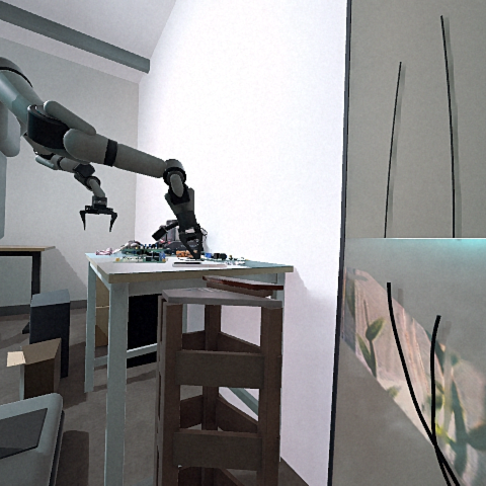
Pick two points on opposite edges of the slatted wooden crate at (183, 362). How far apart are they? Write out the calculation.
Actual size ≈ 29.0 cm
Edges: (155, 382), (281, 386)
Apparent size = √((281 - 155)² + (386 - 382)²) = 126 px
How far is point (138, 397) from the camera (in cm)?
128.8
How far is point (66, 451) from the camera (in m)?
0.951
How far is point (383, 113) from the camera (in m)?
0.597
